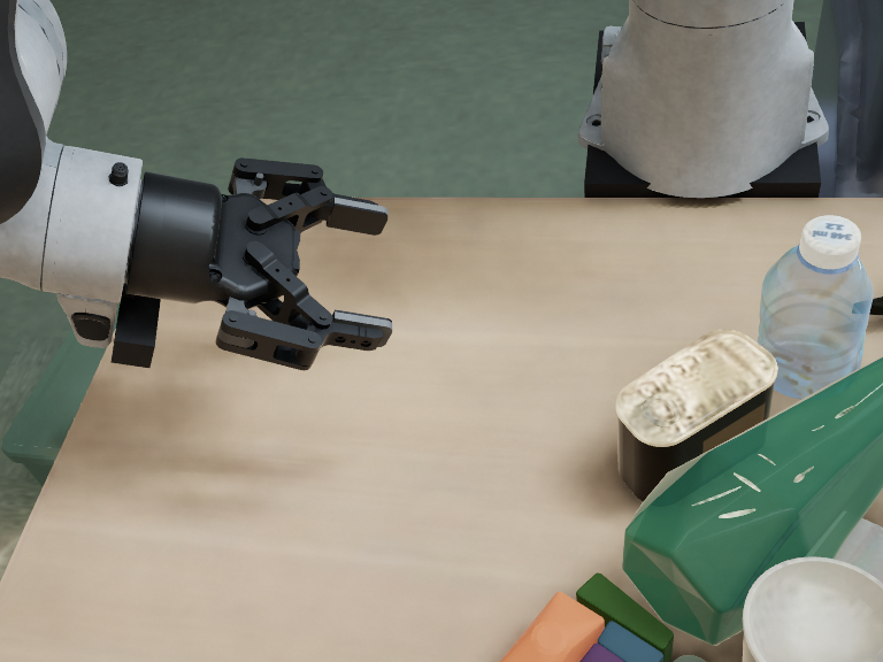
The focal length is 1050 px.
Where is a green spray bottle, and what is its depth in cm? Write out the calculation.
Pixel: (693, 571)
Opposite edges: (752, 427), (842, 544)
Apparent size = sqrt((842 - 752)**2 + (544 - 427)**2) = 148 px
Actual size ~ 7.7 cm
Depth = focal length * actual size / apparent size = 1050 * 7.7 / 148 = 54.6 cm
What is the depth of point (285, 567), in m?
0.67
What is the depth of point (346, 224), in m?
0.70
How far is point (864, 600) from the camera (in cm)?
52.4
